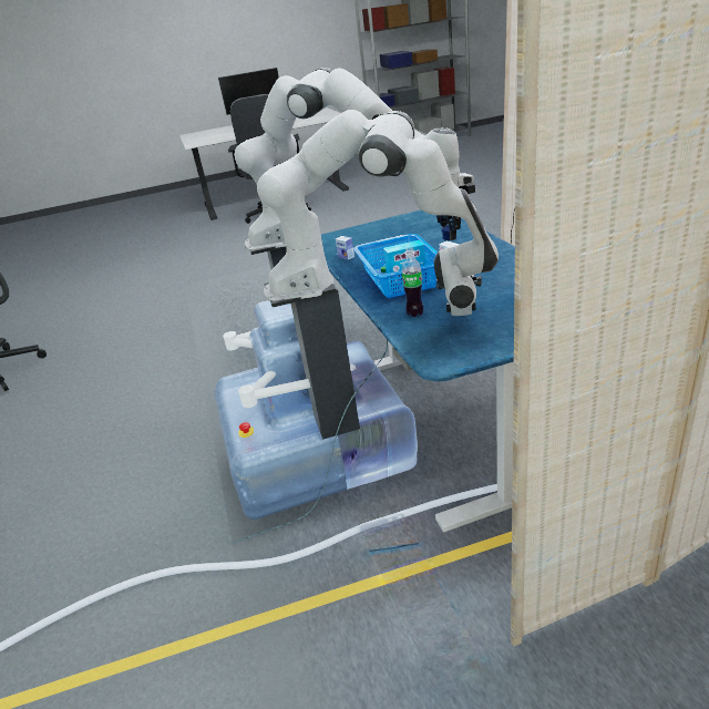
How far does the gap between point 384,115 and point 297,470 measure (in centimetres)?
122.9

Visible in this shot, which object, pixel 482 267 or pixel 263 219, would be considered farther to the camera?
pixel 263 219

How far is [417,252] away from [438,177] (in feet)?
1.897

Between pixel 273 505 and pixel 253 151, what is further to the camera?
pixel 273 505

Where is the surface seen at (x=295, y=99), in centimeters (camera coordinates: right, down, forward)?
(-18.2, -78.4, 179.0)

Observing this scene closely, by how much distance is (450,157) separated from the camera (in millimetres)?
1782

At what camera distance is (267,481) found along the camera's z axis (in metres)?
2.088

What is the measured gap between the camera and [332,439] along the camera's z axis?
6.907ft

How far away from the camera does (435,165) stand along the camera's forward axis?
1471 millimetres

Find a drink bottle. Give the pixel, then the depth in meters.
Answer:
(408, 271), 1.859 meters

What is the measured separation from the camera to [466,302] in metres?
1.647

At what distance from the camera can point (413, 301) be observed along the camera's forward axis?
1916mm

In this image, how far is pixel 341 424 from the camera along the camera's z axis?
207.3cm

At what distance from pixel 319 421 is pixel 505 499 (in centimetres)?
74.4

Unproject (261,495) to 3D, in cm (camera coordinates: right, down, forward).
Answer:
(-33.5, 51.1, 211.0)

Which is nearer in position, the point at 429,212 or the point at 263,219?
the point at 429,212

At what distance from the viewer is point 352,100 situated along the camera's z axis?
1769 mm

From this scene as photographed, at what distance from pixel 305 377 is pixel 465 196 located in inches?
36.66
